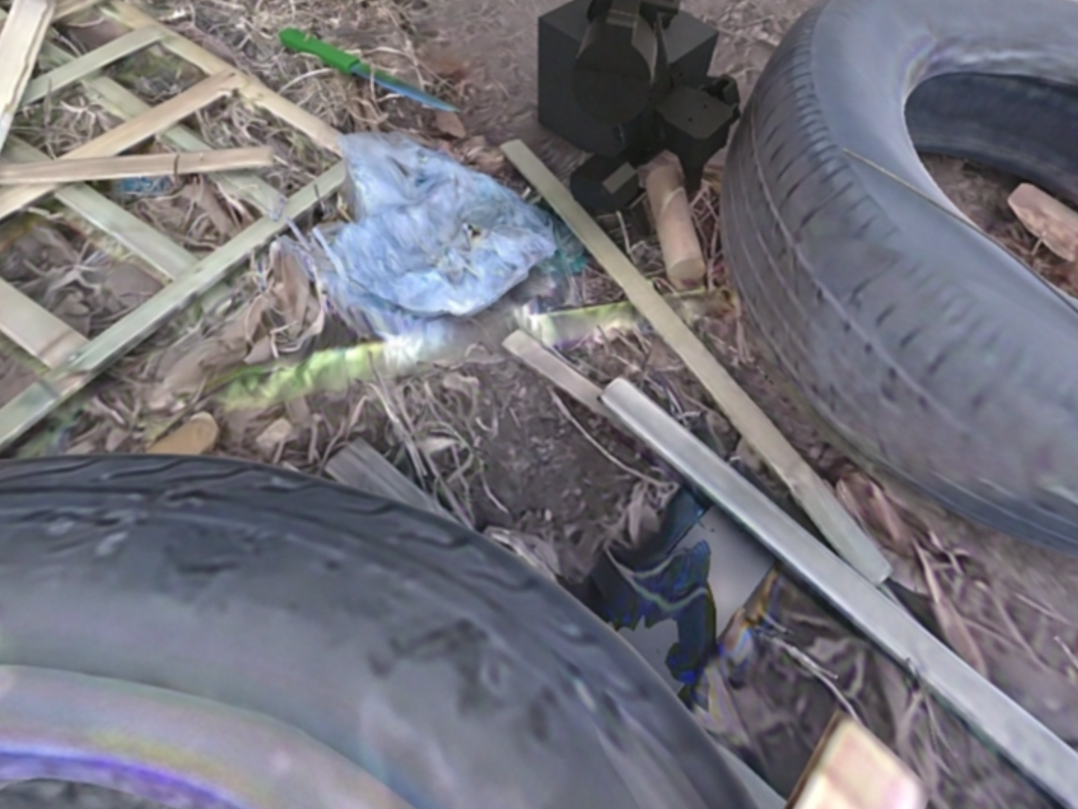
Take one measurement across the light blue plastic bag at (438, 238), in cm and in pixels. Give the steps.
Physical size ≈ 18.6 cm
Endpoints: (345, 170), (507, 289)
Apparent size = √((507 - 345)² + (289 - 170)²) = 201 px
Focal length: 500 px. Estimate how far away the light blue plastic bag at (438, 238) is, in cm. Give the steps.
Distance from the camera = focal length × physical size / apparent size = 500 × 18.6 / 201 = 46.3 cm
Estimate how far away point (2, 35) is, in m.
0.485
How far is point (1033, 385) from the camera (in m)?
0.281
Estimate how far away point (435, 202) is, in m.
0.476
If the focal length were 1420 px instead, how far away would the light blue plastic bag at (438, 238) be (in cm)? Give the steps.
Distance from the camera = focal length × physical size / apparent size = 1420 × 18.6 / 201 = 131.4 cm
